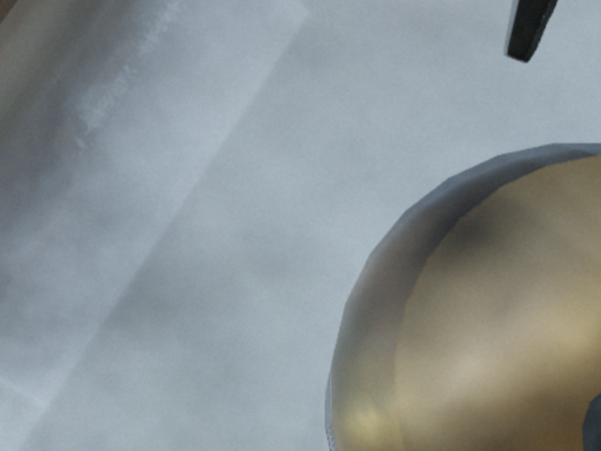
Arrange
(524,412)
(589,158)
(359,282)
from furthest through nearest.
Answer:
(359,282) > (589,158) > (524,412)

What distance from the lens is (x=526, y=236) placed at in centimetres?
19.1

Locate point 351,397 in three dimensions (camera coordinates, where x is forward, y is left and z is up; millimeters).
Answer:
(213, -13, -43)

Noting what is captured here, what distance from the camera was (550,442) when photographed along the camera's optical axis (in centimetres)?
17.0

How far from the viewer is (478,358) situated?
0.182 m

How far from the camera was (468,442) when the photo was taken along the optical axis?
181mm

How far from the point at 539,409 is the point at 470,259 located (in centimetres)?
3.8

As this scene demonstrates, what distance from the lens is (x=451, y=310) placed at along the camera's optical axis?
0.190 meters

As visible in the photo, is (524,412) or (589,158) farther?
(589,158)

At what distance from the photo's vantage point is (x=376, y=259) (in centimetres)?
22.6

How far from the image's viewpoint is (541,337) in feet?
0.571

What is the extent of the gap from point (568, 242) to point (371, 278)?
5.5 cm

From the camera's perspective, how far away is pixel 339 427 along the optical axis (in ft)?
0.716

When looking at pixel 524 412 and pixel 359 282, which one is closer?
pixel 524 412

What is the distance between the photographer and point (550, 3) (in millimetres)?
165

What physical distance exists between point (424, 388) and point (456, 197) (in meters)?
0.053

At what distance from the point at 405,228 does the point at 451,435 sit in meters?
0.061

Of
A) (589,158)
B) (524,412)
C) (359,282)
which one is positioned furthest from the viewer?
(359,282)

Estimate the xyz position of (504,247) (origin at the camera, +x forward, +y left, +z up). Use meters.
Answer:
(0.191, -0.044, -0.005)

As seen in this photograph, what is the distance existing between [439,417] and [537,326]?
0.029 m

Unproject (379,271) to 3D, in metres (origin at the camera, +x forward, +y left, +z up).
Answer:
(0.221, -0.020, -0.012)
